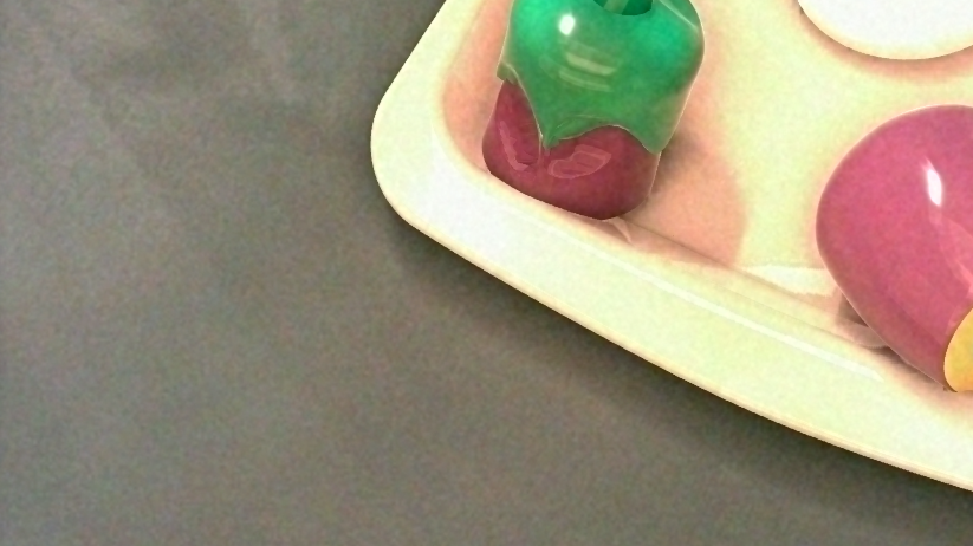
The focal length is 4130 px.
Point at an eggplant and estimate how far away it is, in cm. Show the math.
Location: (586, 115)
Endpoints: (502, 48), (680, 117)
Size in pixels = √((680 − 502)² + (117 − 48)²) = 191 px
Real size ≈ 2.9 cm
Depth = focal length × real size ÷ size in pixels = 4130 × 2.9 ÷ 191 = 62.7 cm
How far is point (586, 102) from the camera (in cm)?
61.1
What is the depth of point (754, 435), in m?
0.615
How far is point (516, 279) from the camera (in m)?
0.619
